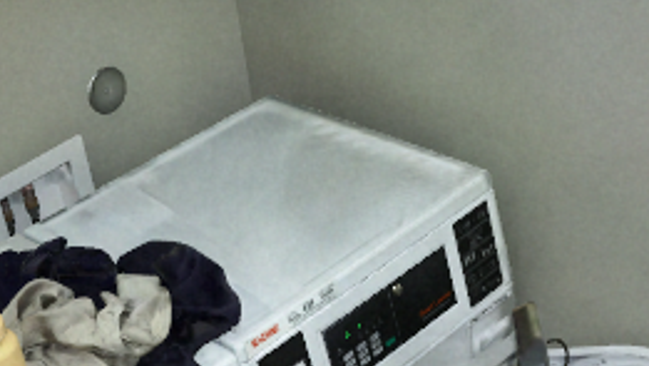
Prompt: Next, the distance between the spot at <642, 300> and the spot at <515, 70>.
1. 0.53 meters 2. 0.81 meters
Response: 1

Prompt: How much is the distance from the spot at <192, 90> to the spot at <508, 143>?
1. 3.77 meters 2. 1.73 meters 3. 0.80 meters 4. 0.37 meters
Response: 3

Prompt: Report the point-to-point distance between the spot at <575, 339> and the spot at <600, 95>.
1. 0.33 meters 2. 0.61 meters 3. 0.18 meters
Response: 2

Prompt: The spot at <192, 90> is further than the spot at <642, 16> by how much?
1. 0.74 meters 2. 0.37 meters
Response: 1

Prompt: What is the depth value of the spot at <515, 70>?
1. 1.15 meters 2. 5.22 meters 3. 11.12 meters 4. 2.45 meters
Response: 4

Prompt: Depth to the spot at <508, 143>, please.
1. 12.12 meters 2. 7.21 meters 3. 2.55 meters 4. 4.29 meters
Response: 3

Prompt: For this image, determine the depth of the spot at <600, 95>.
1. 2.33 meters 2. 5.05 meters
Response: 1

